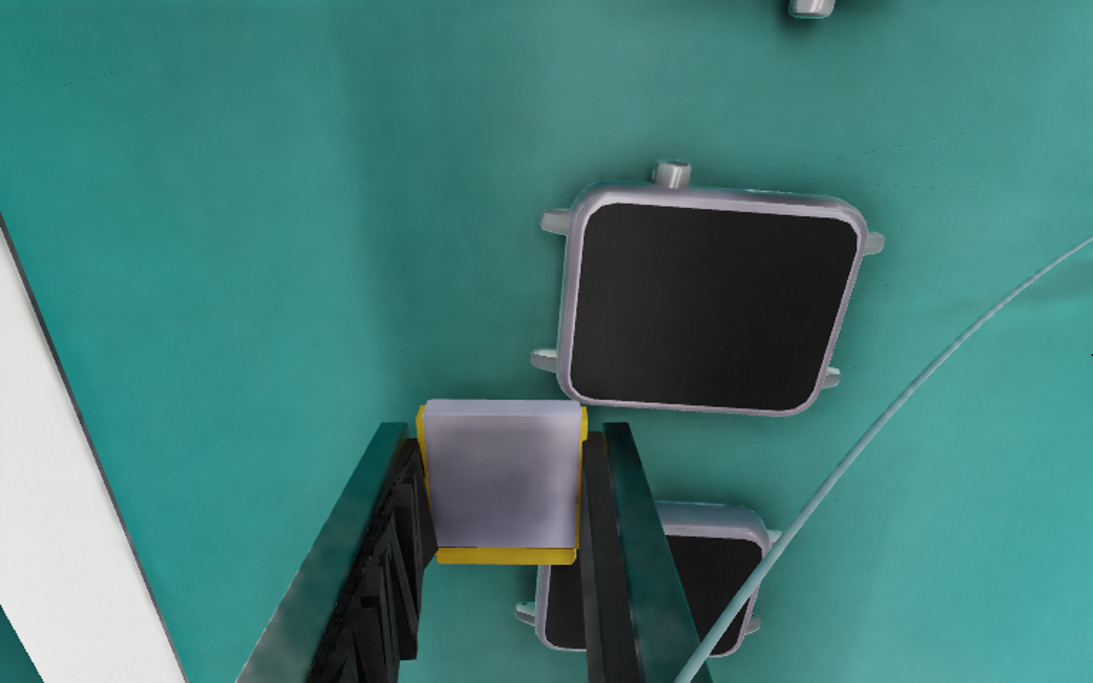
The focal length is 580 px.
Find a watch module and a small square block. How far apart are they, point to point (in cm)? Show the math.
Watch module: at (722, 275), depth ≈ 9.5 cm
Small square block: at (503, 456), depth ≈ 8.2 cm
Difference in the image plane ≈ 4.4 cm
Depth difference = 9.5 - 8.2 = 1.3 cm
Distance = √(difference in the image plane² + depth difference²) = √(4.4² + 1.3²) = 4.6 cm
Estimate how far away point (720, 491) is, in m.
0.13
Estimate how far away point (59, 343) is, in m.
0.11
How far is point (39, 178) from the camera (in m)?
0.10
